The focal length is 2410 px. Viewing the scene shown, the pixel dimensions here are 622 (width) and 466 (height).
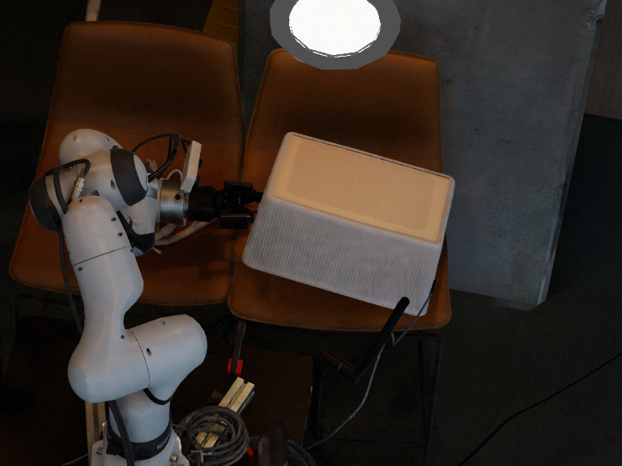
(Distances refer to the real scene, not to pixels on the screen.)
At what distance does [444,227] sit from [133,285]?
758 millimetres

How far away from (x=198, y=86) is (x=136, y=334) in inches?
36.08

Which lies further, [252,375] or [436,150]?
[436,150]

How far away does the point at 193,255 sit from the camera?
16.209 feet

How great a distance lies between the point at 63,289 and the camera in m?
4.90

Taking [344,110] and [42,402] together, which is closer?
[42,402]

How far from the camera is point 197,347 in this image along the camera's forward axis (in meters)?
4.27

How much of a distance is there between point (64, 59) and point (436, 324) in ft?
3.12

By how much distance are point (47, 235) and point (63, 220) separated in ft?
2.29

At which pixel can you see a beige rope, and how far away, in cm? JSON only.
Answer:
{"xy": [176, 239], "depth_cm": 496.8}

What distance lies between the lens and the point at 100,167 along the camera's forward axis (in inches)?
169.97

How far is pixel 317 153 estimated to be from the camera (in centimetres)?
485.2

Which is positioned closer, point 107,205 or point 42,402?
point 107,205

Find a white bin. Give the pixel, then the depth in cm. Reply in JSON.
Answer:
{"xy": [323, 239], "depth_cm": 469.1}

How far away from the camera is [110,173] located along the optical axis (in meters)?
4.31

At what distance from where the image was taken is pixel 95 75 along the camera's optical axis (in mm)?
5031

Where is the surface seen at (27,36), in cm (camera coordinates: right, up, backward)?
(-66.3, 46.1, -562.9)

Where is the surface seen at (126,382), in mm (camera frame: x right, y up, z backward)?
(-323, -262, -4227)

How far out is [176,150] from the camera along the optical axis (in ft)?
15.61
